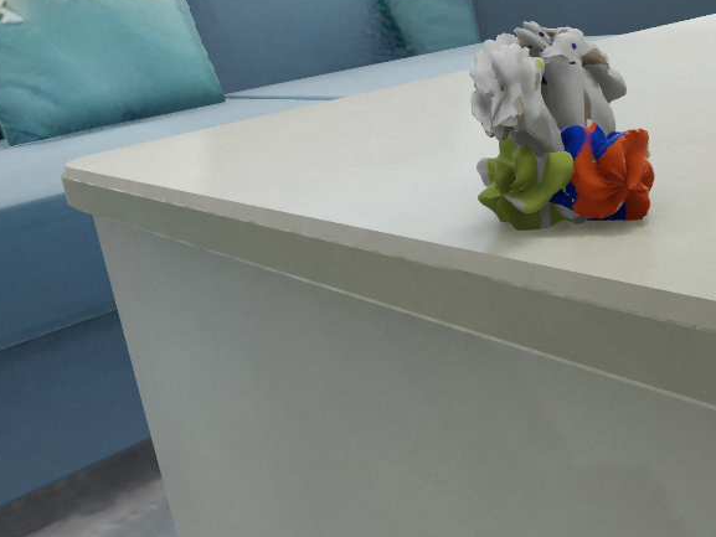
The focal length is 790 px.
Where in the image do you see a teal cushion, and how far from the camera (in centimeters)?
(119, 17), 133.5 centimeters

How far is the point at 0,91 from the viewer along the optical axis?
1228 mm

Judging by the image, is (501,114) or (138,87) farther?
(138,87)

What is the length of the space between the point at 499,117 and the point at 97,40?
4.129 ft

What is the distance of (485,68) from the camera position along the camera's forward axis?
7.46 inches

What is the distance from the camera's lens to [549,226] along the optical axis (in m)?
0.19

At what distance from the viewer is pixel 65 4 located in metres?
1.29

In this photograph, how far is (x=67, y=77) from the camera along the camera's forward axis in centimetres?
127.1

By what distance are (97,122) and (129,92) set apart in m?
0.07

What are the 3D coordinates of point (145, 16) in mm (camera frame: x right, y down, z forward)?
(-357, -424, 1366)

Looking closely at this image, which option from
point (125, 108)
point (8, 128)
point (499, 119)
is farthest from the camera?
point (125, 108)

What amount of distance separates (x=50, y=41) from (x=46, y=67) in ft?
0.15

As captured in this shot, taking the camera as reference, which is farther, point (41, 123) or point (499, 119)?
point (41, 123)

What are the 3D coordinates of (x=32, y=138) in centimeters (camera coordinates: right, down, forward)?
(-50.2, -20.1, 125.0)

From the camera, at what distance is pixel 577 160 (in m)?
0.18

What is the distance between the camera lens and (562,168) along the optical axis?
185mm

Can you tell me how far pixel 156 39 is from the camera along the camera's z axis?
136.5cm

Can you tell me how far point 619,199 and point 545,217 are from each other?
1.8 cm
